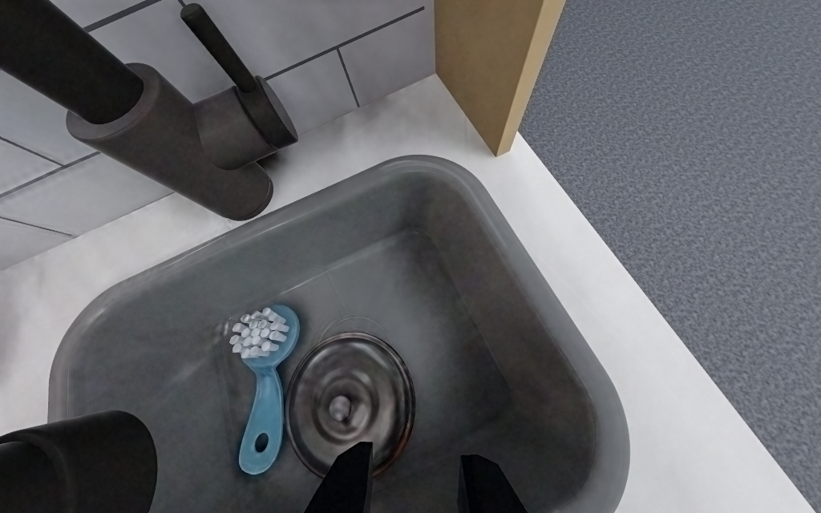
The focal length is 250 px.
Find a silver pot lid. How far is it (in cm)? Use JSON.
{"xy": [361, 399], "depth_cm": 16.1}
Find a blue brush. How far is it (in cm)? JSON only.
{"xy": [254, 342], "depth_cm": 16.1}
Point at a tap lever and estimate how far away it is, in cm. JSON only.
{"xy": [261, 109], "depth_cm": 10.4}
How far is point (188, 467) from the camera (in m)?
0.145
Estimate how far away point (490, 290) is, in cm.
14.0
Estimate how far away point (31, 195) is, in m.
0.129
